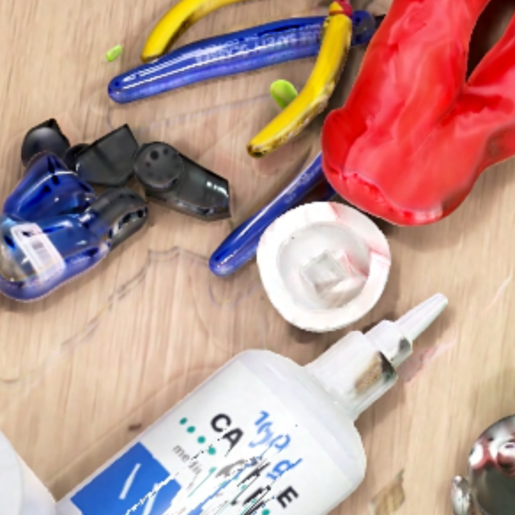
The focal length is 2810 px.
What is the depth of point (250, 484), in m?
0.914
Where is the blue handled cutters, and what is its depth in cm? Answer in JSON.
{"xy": [308, 36], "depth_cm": 97.9}
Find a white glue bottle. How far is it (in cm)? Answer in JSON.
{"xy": [160, 512], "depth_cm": 90.9}
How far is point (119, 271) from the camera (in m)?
0.968
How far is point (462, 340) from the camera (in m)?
0.968
